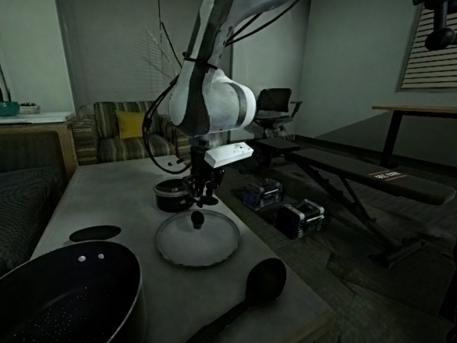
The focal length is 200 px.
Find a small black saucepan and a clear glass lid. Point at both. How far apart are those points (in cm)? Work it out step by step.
Small black saucepan: pixel (174, 204), depth ≈ 64.3 cm
Clear glass lid: pixel (214, 230), depth ≈ 53.0 cm
Difference in the image plane ≈ 13.6 cm
Depth difference = 64.3 - 53.0 = 11.3 cm
Straight-line distance = √(difference in the image plane² + depth difference²) = √(13.6² + 11.3²) = 17.7 cm
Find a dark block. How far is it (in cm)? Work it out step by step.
Pixel: (252, 198)
Edges: (243, 199), (282, 188)
Apparent size = √((282 - 243)² + (199 - 188)²) = 41 px
Physical size ≈ 32.2 cm
Depth = focal length · physical size / apparent size = 200 · 32.2 / 41 = 157.1 cm
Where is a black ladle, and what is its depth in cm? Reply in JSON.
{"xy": [259, 290], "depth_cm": 39.9}
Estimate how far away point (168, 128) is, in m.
1.897
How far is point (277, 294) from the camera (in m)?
0.377
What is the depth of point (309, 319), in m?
0.351
